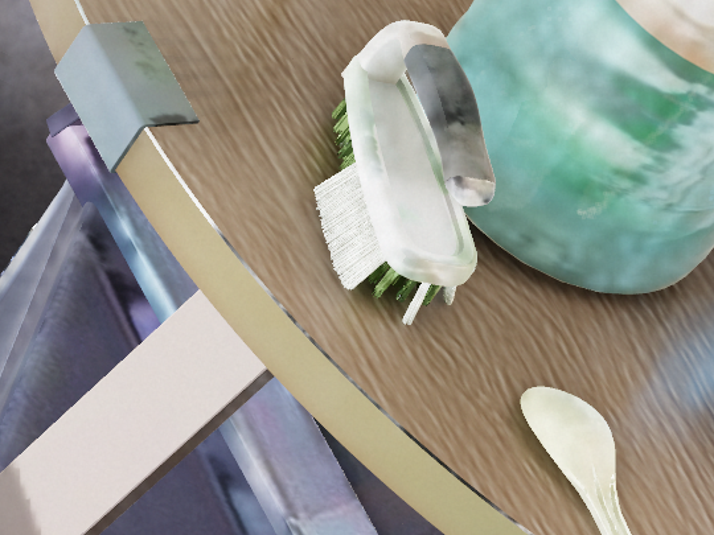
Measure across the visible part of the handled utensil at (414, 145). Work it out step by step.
Actual size ≈ 10.2 cm
Opposite edges: (378, 296), (441, 33)
Apparent size = √((441 - 378)² + (296 - 33)²) = 270 px
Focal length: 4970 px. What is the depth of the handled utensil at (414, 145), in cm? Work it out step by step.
Depth = focal length · actual size / apparent size = 4970 · 10.2 / 270 = 187.8 cm
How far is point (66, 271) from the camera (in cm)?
241.6
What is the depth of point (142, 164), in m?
1.842
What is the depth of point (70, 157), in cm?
246.9
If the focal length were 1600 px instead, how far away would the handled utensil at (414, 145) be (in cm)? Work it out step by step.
Depth = focal length · actual size / apparent size = 1600 · 10.2 / 270 = 60.4 cm
